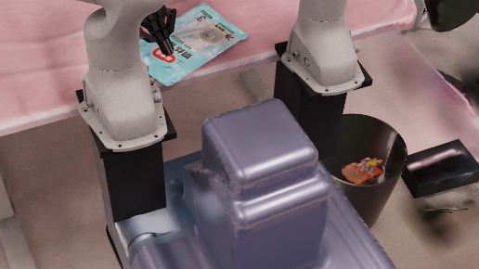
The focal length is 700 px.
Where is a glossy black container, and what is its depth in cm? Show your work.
Location: (449, 160)
Endpoints: (403, 180), (474, 158)
Apparent size = √((474 - 403)² + (180 - 158)²) = 74 px
Physical size ≈ 26.8 cm
Distance = focal length × physical size / apparent size = 700 × 26.8 / 74 = 253.5 cm
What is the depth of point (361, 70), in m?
1.720
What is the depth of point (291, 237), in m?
1.616
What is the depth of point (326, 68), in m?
1.638
